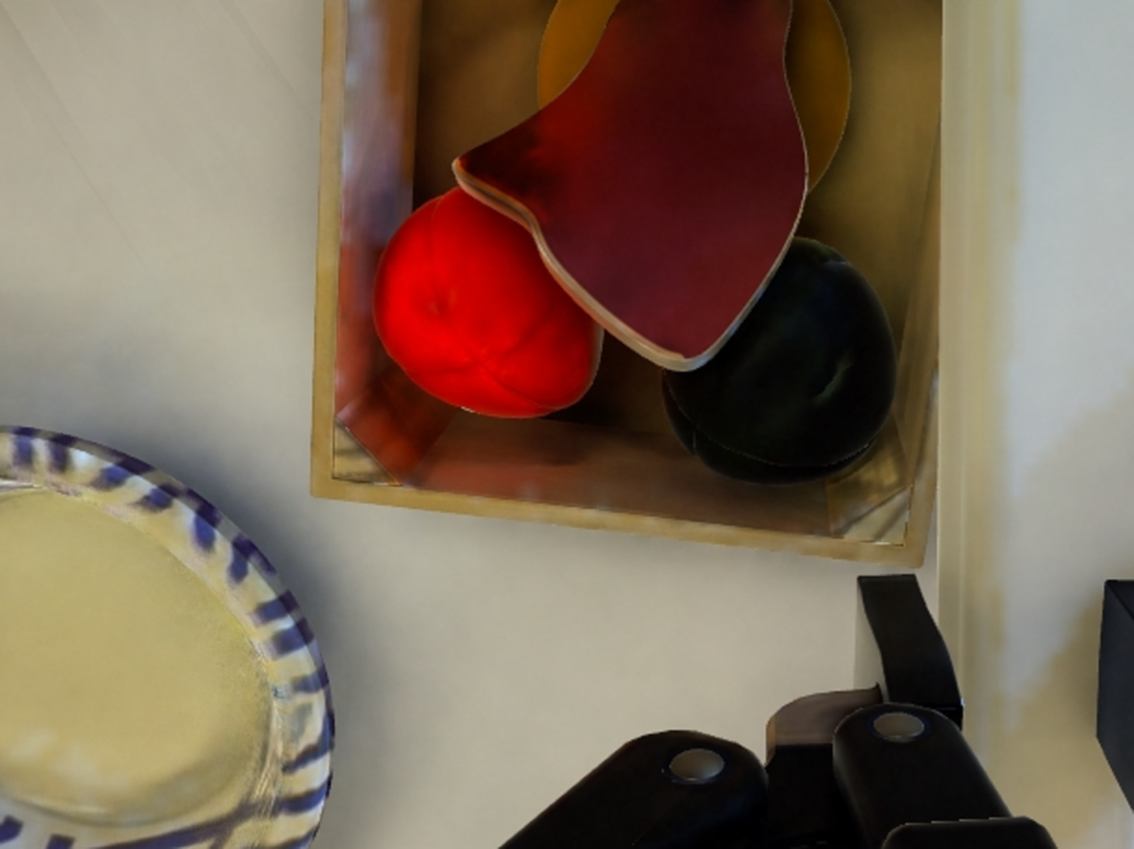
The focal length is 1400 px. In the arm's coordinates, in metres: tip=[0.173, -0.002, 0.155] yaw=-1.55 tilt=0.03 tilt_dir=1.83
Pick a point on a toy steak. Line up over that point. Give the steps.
Toy steak: pixel (664, 91)
Spot straight below the gripper: (887, 325)
Gap right in the picture ~ -0.049 m
Gap up in the picture ~ 0.059 m
Picture right, in the arm's axes = (cos(yaw), sin(yaw)) = (cos(-1.55), sin(-1.55)) = (0.021, -1.000)
Picture up, in the arm's axes = (-sin(yaw), cos(yaw)) = (1.000, 0.021)
Move = gap right * picture right + gap up * picture up = -0.049 * (0.021, -1.000) + 0.059 * (1.000, 0.021) = (0.058, 0.050) m
Target = tip + move = (0.173, -0.002) + (0.058, 0.050) = (0.231, 0.048) m
Distance to move = sqrt(0.058**2 + 0.050**2) = 0.077 m
Lined up to begin with (within 0.02 m)? 0.077 >= 0.02, so no
